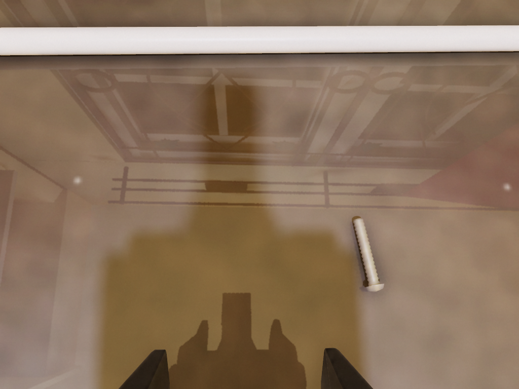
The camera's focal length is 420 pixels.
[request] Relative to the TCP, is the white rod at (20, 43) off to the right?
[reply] nope
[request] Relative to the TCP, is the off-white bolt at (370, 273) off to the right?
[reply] yep
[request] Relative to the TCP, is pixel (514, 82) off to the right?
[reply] yep
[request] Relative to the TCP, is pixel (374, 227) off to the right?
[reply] yep
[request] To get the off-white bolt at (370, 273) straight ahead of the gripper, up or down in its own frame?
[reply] down
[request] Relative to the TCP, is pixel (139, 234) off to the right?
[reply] nope
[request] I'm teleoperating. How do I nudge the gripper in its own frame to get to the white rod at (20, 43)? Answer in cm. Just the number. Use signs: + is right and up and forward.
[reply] -10.1, 6.7, 12.4
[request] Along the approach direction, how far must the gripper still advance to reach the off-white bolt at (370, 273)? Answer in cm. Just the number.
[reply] 6.7
